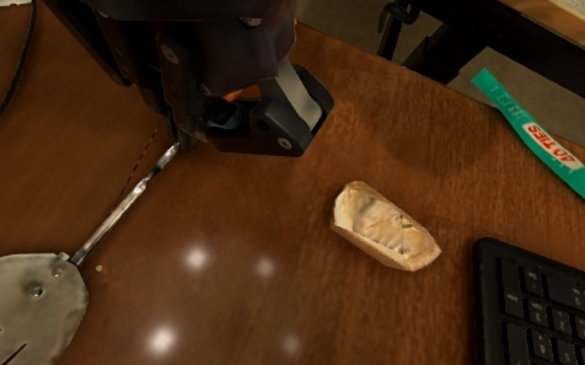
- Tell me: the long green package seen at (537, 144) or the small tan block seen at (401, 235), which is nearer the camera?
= small tan block
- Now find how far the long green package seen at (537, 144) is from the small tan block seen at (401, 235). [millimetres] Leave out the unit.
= 197
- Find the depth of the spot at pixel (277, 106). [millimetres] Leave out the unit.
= 98
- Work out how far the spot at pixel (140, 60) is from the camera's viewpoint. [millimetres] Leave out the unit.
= 106
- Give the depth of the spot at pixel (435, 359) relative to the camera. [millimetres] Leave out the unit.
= 194
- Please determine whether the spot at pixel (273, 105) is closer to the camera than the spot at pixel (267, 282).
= yes
